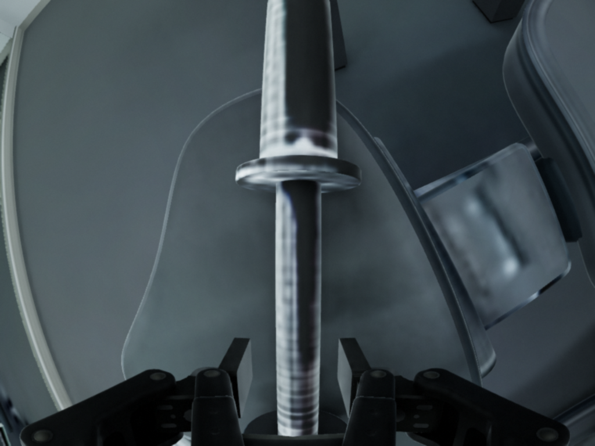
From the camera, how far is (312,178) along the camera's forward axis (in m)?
0.157

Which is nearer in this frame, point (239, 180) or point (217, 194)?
point (239, 180)

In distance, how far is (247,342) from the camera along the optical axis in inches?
5.15

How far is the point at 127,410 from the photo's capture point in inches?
2.67

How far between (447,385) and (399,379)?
2.2 centimetres

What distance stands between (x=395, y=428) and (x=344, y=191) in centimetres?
16.0

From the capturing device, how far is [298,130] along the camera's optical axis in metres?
0.152

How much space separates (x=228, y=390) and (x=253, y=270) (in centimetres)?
13.4

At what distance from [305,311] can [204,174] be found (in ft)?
0.452

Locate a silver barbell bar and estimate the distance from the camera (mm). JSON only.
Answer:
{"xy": [289, 87], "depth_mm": 154}

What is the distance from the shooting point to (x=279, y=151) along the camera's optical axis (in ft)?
0.503

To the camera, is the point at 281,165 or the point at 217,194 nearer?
the point at 281,165

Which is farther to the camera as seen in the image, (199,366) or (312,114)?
(199,366)

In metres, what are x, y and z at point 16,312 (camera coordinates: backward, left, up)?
(-0.909, 1.259, -0.402)

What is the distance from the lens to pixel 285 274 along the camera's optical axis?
0.159m

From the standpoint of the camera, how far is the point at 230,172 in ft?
0.739

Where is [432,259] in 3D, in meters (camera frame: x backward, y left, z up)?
(-0.185, -0.088, -0.024)

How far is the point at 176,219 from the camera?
0.236 meters
